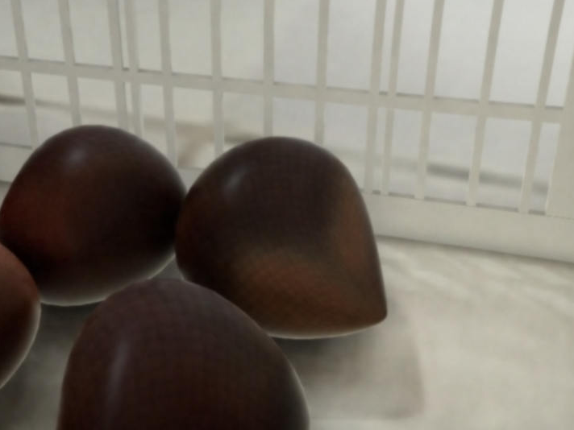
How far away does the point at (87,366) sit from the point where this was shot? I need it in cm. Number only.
14.4
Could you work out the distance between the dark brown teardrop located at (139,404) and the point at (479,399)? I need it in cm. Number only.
9.5
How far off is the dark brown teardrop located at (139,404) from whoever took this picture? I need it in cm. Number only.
13.8
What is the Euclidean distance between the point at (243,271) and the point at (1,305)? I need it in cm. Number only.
5.2
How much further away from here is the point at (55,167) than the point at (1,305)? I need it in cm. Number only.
3.0
